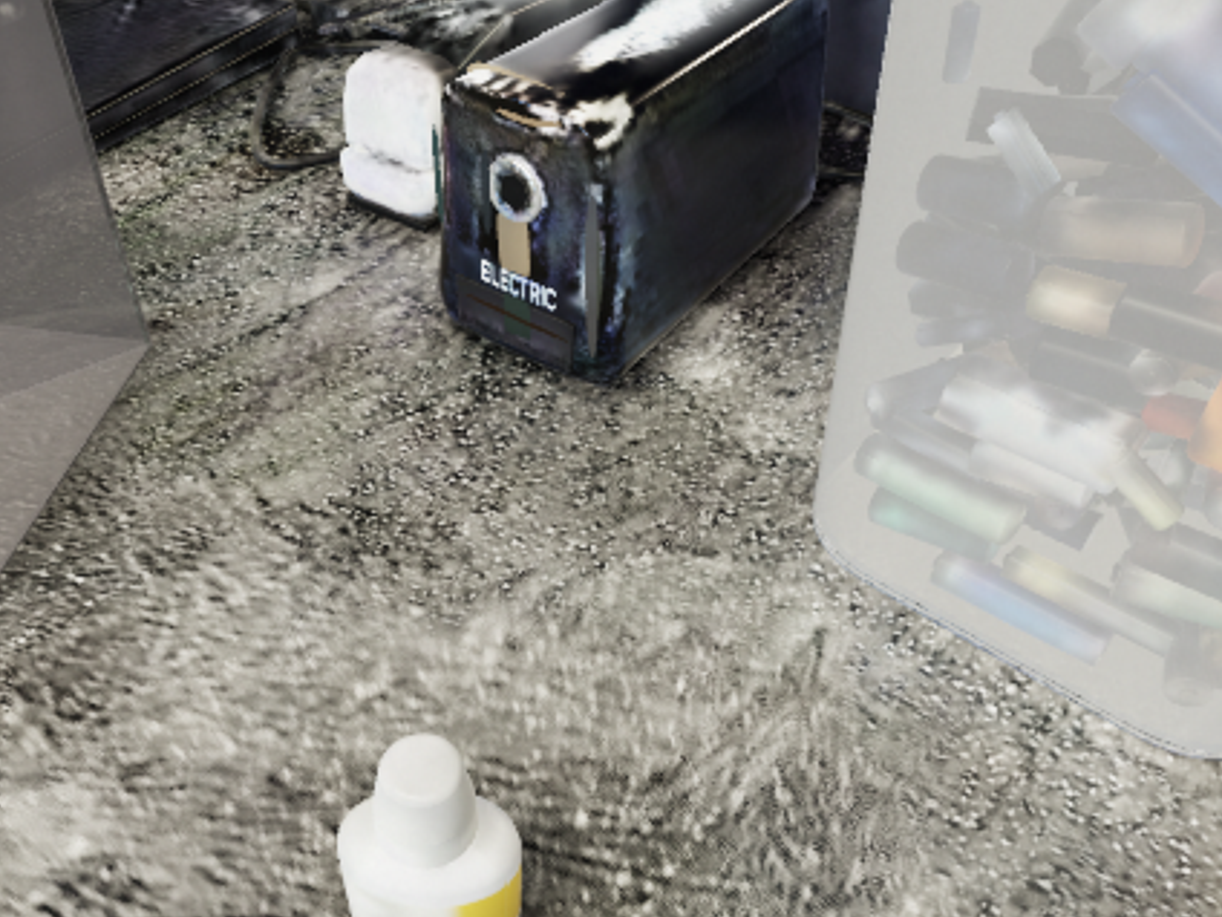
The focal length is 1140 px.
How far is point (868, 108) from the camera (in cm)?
56.5
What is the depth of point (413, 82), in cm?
45.6
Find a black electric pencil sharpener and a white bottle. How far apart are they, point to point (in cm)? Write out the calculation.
Black electric pencil sharpener: pixel (606, 223), depth ≈ 37.2 cm
White bottle: pixel (488, 875), depth ≈ 24.9 cm
Difference across the image ≈ 18.1 cm
Depth difference = 37.2 - 24.9 = 12.3 cm
Total distance = √(difference across the image² + depth difference²) = √(18.1² + 12.3²) = 21.9 cm
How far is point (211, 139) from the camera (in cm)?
55.3
